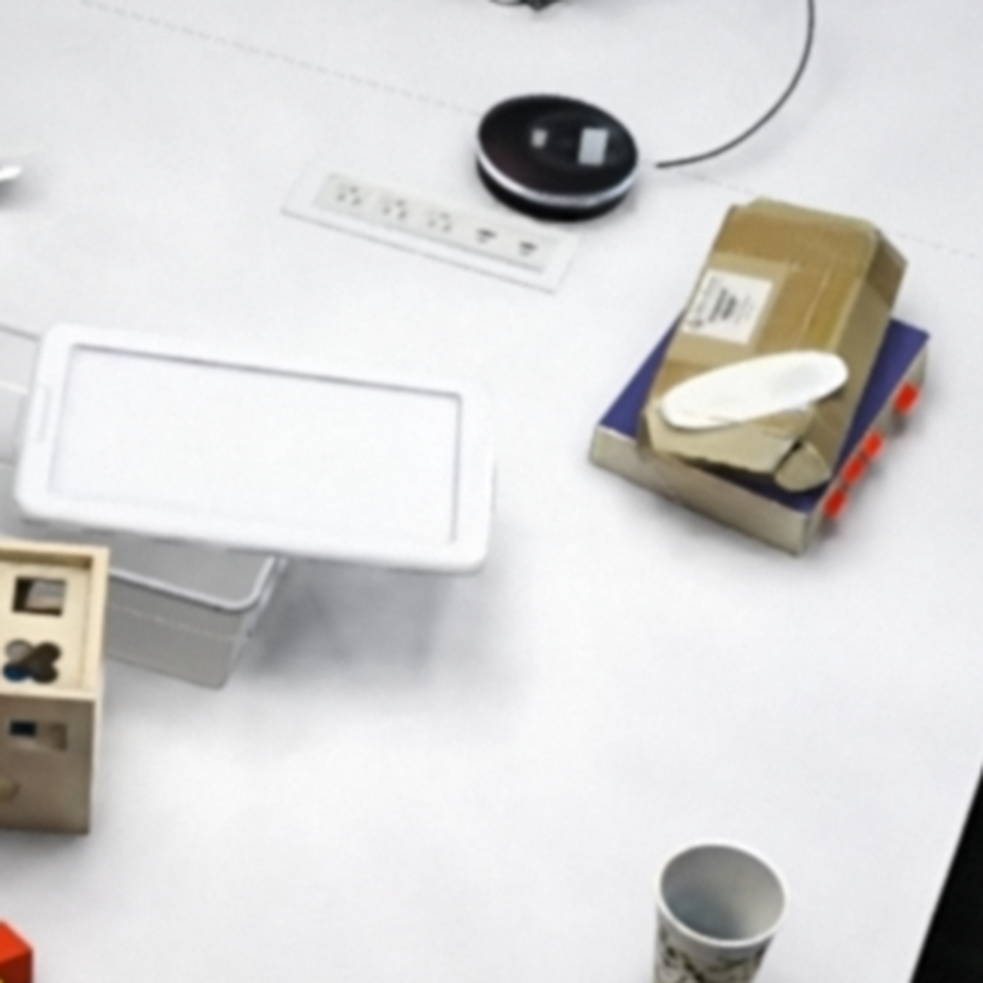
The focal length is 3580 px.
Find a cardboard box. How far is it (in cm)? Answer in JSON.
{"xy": [813, 299], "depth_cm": 277.6}
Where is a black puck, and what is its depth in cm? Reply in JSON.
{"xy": [566, 135], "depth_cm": 297.0}
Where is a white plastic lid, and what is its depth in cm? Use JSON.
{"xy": [198, 407], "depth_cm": 257.2}
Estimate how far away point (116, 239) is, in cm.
285.8
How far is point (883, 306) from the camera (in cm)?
280.3
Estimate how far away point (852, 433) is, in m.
2.756
